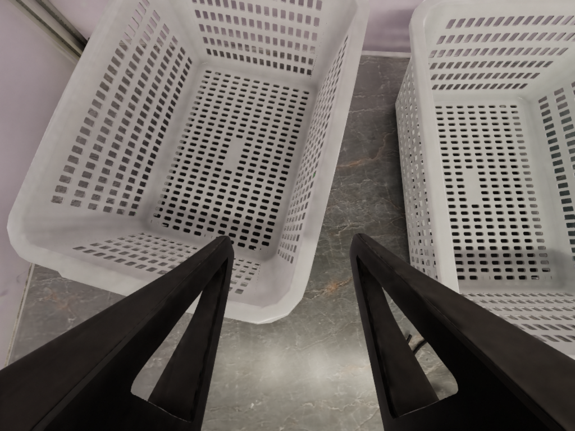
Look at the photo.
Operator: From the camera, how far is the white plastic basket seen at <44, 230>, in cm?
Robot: 17.2 cm
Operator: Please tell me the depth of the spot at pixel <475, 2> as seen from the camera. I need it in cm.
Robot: 19.0 cm
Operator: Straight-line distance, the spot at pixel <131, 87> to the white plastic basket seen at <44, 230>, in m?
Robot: 0.177 m
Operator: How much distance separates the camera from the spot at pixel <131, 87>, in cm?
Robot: 21.9 cm
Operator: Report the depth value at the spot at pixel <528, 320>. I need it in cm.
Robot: 18.0 cm
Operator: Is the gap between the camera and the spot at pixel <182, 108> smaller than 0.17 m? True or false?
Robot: false
